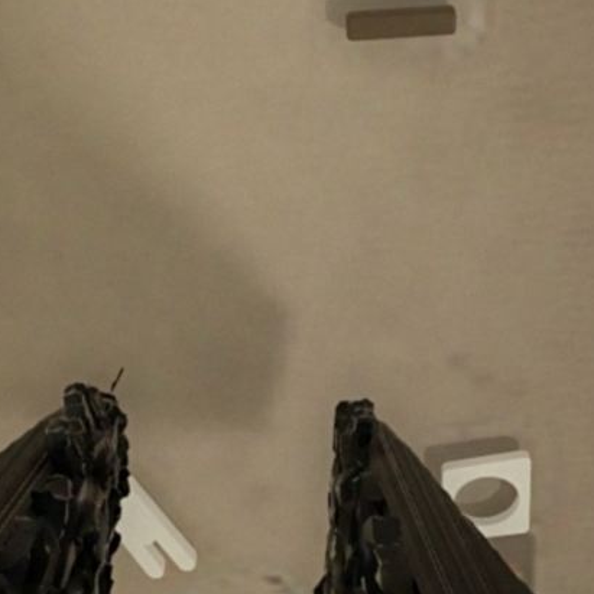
Depth of the spot at pixel (408, 508) from the viewer?
1) 0.074 meters 2) 0.048 meters 3) 0.030 meters
-> 1
Ranking the spot at pixel (146, 503) and the spot at pixel (81, 551) by distance from the camera, which comes out farther?
1) the spot at pixel (146, 503) 2) the spot at pixel (81, 551)
-> 1
Work out how far the spot at pixel (409, 457) is from the camera's viewpoint.
1) 0.009 meters 2) 0.040 meters 3) 0.084 meters 4) 0.019 meters
-> 3
Checking: how far is the spot at pixel (41, 536) from my camera right now?
1) 0.067 meters 2) 0.032 meters
-> 1
the depth at the spot at pixel (120, 431)?
1) 0.094 meters 2) 0.167 meters
-> 1
Say the depth of the spot at pixel (376, 20).
1) 0.025 meters 2) 0.046 meters 3) 0.150 meters 4) 0.083 meters
-> 4
